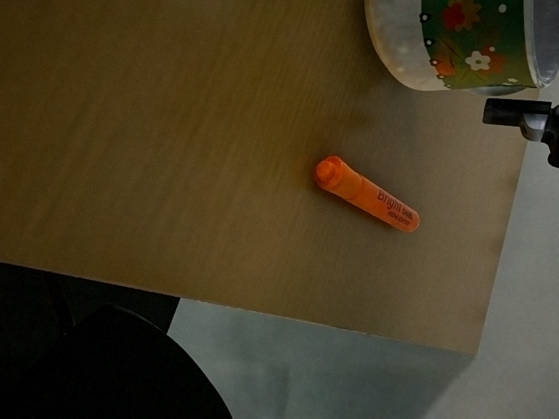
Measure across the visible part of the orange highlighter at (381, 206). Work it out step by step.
True size ≈ 1.7 cm
Edges: (376, 216), (389, 194)
Size in pixels = √((389 − 376)² + (216 − 194)²) = 26 px
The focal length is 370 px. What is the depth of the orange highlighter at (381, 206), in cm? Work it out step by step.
Depth = focal length × true size / size in pixels = 370 × 1.7 / 26 = 24.2 cm
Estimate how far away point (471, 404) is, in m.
0.531
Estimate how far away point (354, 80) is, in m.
0.228
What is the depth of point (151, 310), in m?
0.965
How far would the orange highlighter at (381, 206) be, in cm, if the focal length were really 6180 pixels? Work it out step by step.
Depth = focal length × true size / size in pixels = 6180 × 1.7 / 26 = 404.1 cm
